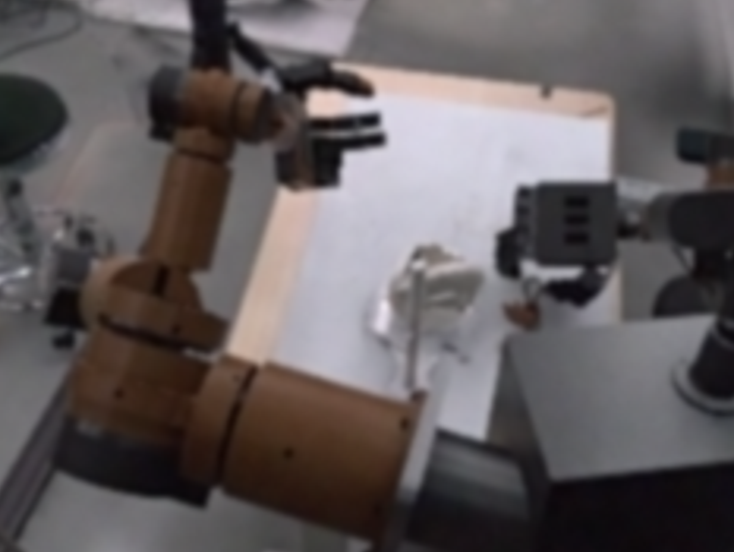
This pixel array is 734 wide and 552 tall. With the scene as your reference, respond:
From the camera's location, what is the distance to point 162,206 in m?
1.239

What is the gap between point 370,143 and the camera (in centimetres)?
157.9

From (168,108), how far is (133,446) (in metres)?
0.496

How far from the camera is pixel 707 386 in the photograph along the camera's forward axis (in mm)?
850

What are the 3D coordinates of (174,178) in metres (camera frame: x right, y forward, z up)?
(-0.234, 1.233, 0.118)

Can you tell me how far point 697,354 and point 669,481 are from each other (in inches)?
4.34

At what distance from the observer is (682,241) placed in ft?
2.484

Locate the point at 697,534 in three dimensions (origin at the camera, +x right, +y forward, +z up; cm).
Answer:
(29.3, 89.4, -23.0)

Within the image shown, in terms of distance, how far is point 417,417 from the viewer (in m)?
0.882

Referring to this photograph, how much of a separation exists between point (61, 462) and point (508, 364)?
411 mm

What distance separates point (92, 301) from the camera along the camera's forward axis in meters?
1.049

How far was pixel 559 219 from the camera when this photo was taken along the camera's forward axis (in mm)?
1495

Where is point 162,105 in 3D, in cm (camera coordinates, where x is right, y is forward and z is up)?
(-25.1, 124.4, 20.8)

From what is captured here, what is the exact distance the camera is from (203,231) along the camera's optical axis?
1238mm

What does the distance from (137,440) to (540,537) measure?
36.3cm

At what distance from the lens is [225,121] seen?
1.233 m

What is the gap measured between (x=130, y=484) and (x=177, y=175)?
17.84 inches
